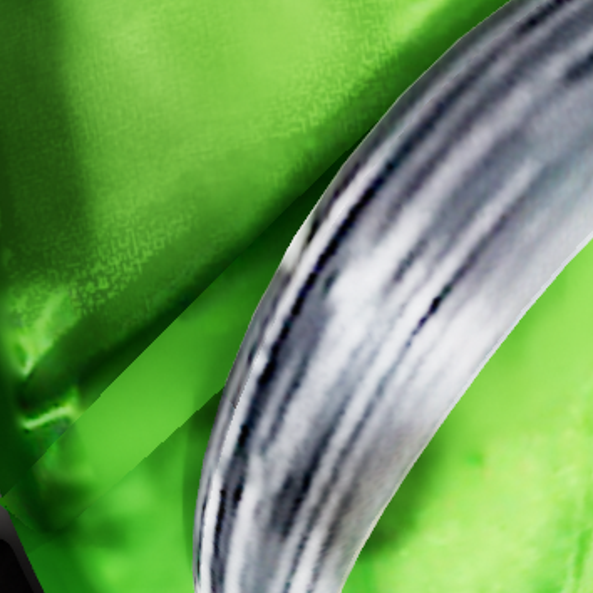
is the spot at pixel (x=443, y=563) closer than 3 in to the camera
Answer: No
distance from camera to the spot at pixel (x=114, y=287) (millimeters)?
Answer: 147
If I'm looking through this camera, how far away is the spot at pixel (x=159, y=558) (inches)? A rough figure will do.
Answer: 7
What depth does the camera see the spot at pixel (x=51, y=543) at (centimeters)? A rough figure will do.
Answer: 17
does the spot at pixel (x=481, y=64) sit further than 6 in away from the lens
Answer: No
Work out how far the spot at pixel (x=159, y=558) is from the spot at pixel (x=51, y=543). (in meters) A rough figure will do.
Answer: 0.04
